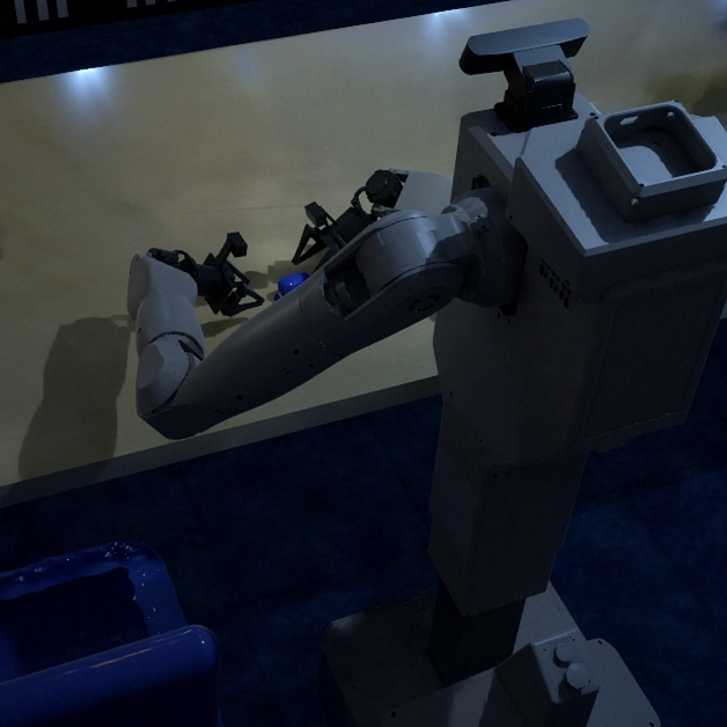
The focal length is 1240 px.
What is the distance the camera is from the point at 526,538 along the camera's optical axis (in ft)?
6.634

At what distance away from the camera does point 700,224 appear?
139.5 cm

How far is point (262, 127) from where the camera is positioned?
2.789 meters

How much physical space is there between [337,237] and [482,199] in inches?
29.38

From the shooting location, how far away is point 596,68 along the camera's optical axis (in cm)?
304.7

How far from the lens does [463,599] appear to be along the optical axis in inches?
82.59

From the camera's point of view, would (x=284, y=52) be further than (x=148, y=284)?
Yes

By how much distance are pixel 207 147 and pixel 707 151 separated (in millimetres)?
1530

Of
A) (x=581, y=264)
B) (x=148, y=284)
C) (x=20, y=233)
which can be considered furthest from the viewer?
(x=20, y=233)

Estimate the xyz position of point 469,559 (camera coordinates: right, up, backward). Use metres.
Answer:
(0.171, -0.316, -2.005)

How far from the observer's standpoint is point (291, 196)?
102.92 inches

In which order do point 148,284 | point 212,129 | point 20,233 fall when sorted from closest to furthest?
point 148,284 → point 20,233 → point 212,129

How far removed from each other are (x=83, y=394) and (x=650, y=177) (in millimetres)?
1145

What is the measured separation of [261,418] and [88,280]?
0.492m

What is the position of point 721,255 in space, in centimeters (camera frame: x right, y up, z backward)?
(41.5, 12.6, -144.3)

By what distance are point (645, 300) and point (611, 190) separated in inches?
5.41

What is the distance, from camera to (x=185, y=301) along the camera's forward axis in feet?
6.547

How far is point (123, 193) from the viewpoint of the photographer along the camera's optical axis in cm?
258.9

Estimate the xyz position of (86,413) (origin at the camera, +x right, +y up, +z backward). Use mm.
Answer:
(-478, -87, -2142)

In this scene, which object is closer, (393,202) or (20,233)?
(393,202)

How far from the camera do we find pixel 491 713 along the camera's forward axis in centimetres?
211.2

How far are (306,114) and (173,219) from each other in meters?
0.482

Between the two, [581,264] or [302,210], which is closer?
[581,264]
